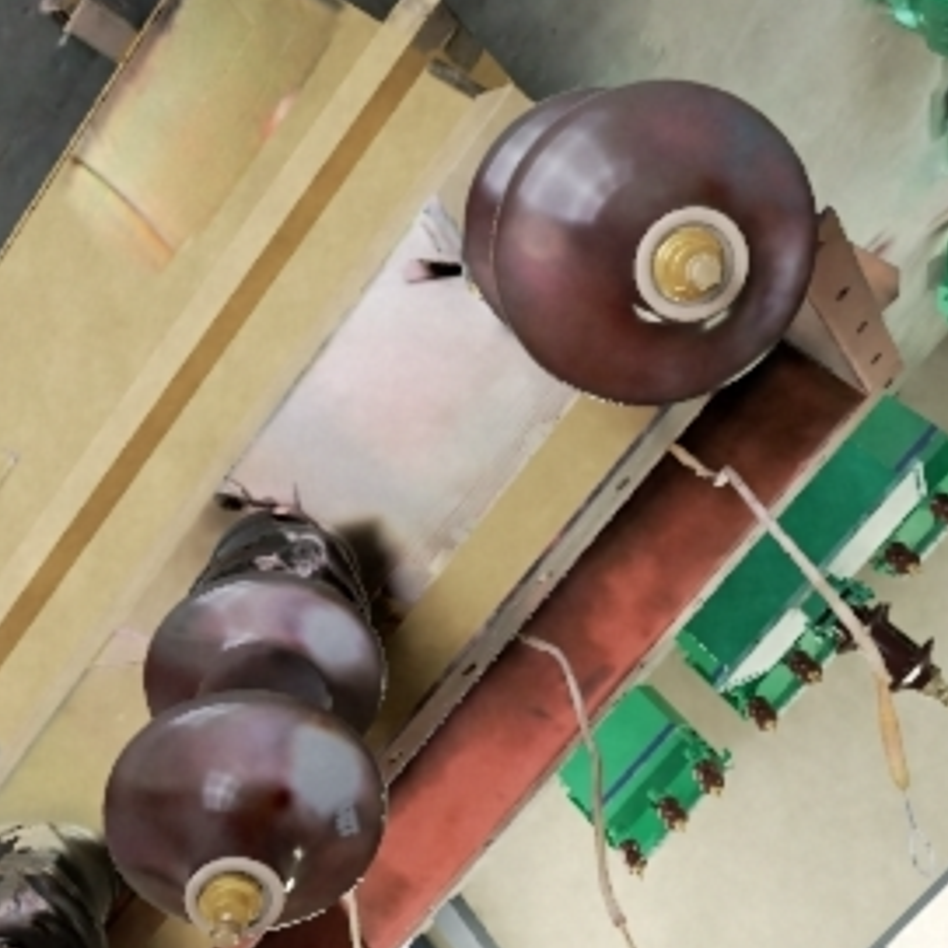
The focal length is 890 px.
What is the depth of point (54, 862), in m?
0.661
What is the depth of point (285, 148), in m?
0.827
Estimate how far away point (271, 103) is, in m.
0.850
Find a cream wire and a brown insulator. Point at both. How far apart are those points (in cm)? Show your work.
Cream wire: pixel (844, 613), depth ≈ 36.7 cm
Brown insulator: pixel (288, 659), depth ≈ 49.0 cm
Gap across the image ≈ 25.3 cm
Depth gap = 49.0 − 36.7 = 12.3 cm
Distance = √(gap across the image² + depth gap²) = √(25.3² + 12.3²) = 28.1 cm
